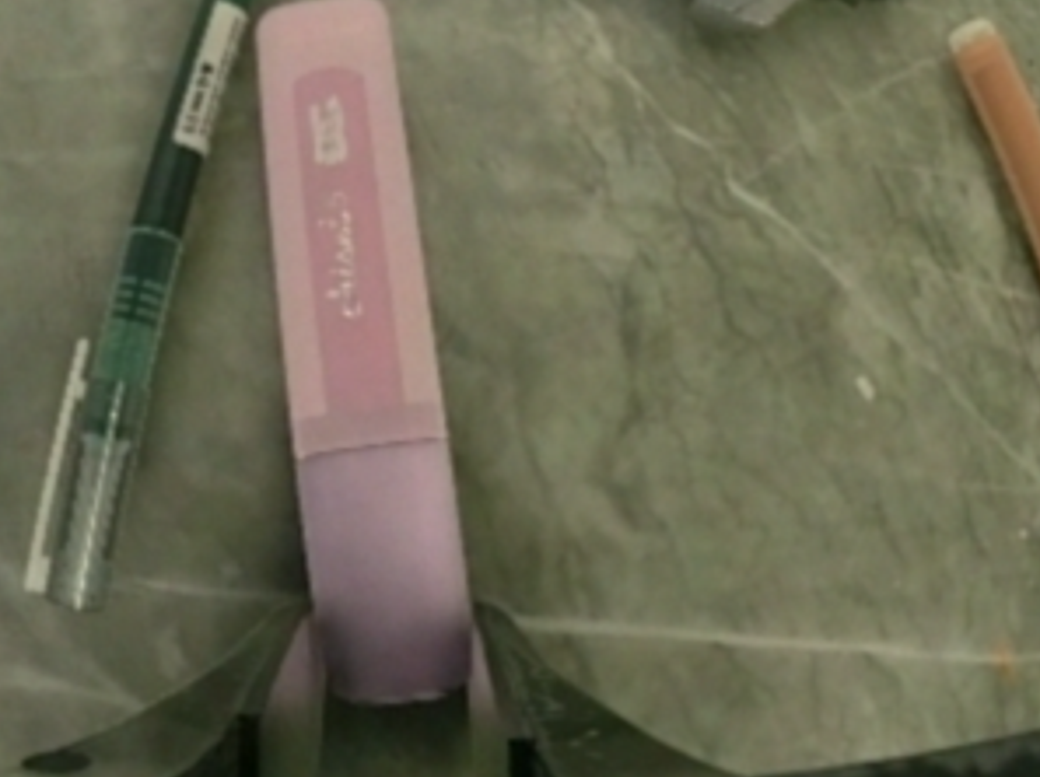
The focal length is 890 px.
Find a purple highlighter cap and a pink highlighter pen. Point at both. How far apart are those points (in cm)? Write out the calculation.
Purple highlighter cap: pixel (376, 579), depth ≈ 13.0 cm
Pink highlighter pen: pixel (365, 302), depth ≈ 13.6 cm
Difference across the image ≈ 4.2 cm
Depth difference = 13.6 − 13.0 = 0.6 cm
Total distance = √(difference across the image² + depth difference²) = √(4.2² + 0.6²) = 4.2 cm
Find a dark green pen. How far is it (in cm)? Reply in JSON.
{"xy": [131, 362], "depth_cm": 14.4}
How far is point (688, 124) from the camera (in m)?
0.161
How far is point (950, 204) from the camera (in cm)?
15.9
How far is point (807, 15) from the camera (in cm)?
16.5
